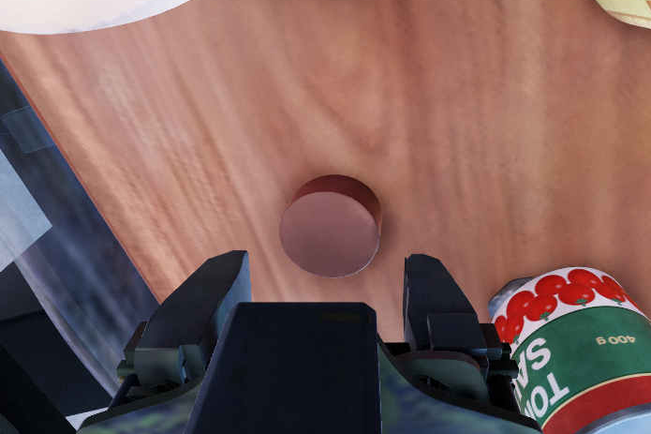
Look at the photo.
Robot, is the surface at 45,95 under 100 mm from your finger tips?
no
To point the jaws dead-on at the surface at 636,288, how much should they move horizontally and vertically in the gripper frame?
I'd say 145 mm to the right and 45 mm down.
lateral/vertical alignment correction for the surface at 578,125
98 mm to the right and 36 mm up should do it.
Is the round block at 327,244 less than 20 mm from the gripper's fingertips?
no
Looking down the gripper's axis, how far ahead of the tips is the surface at 636,288?
Close to 49 mm.
